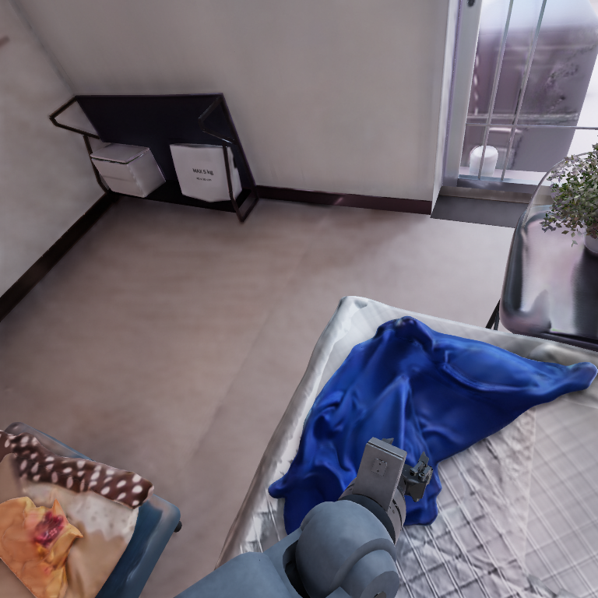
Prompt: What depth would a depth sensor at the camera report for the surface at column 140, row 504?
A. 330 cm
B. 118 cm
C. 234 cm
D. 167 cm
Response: B

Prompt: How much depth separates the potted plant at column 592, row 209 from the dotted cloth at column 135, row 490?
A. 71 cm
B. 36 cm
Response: B

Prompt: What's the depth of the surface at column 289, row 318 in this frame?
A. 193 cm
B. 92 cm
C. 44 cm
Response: A

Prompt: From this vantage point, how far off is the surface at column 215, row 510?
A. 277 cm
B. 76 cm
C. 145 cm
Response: C

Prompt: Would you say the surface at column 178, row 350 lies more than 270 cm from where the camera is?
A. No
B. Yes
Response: A

